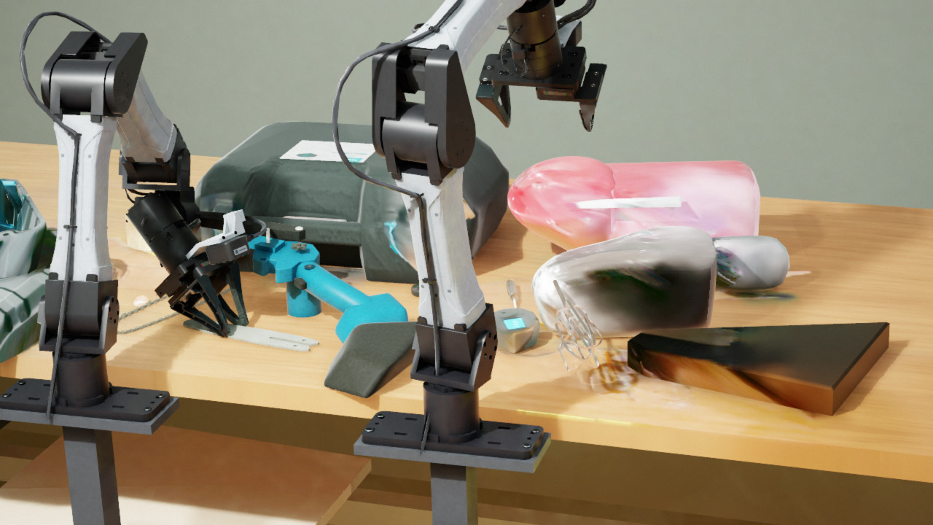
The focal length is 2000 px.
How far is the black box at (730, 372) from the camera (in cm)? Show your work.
Physical size ≈ 26.9 cm
Opposite edges: (644, 376), (870, 368)
Size in the image = √((870 − 644)² + (376 − 368)²) = 226 px
Distance from the camera = focal length × physical size / size in the image = 2000 × 26.9 / 226 = 238.1 cm
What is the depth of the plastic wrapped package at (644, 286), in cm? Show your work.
Physical size ≈ 22.9 cm
Opposite edges: (543, 323), (716, 261)
Size in the image = √((716 − 543)² + (323 − 261)²) = 184 px
Distance from the camera = focal length × physical size / size in the image = 2000 × 22.9 / 184 = 248.9 cm
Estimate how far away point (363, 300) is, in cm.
252.3
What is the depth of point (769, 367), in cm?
233.5
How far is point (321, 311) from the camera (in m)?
2.638
